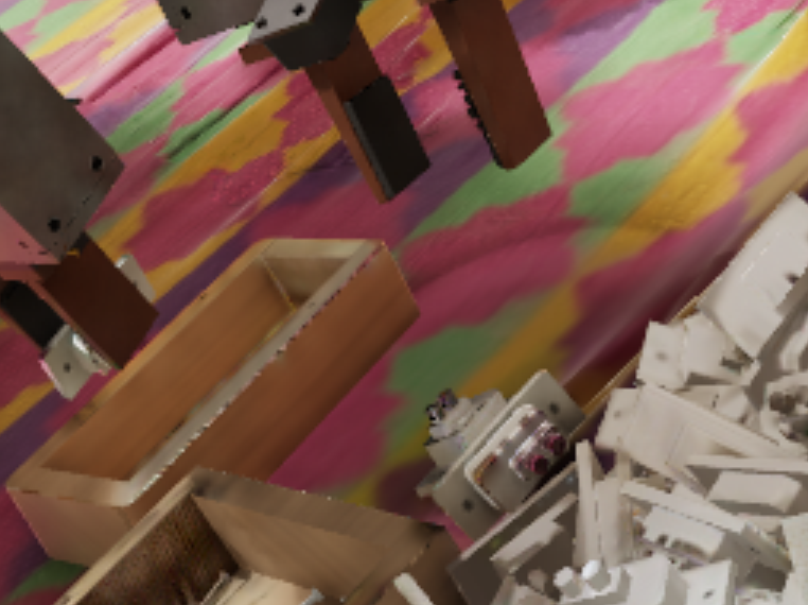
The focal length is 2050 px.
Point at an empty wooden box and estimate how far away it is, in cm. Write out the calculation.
Pixel: (246, 415)
Edges: (54, 557), (383, 242)
Size in the image = √((383 − 54)² + (557 − 242)²) = 455 px
True size ≈ 17.8 cm
Depth = focal length × true size / size in the image = 2050 × 17.8 / 455 = 80.2 cm
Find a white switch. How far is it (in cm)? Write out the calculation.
Pixel: (516, 456)
Edges: (453, 521), (567, 395)
Size in the image = √((567 − 453)² + (521 − 395)²) = 170 px
True size ≈ 5.6 cm
Depth = focal length × true size / size in the image = 2050 × 5.6 / 170 = 67.5 cm
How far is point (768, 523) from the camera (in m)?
0.547
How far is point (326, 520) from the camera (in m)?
0.642
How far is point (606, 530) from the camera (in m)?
0.575
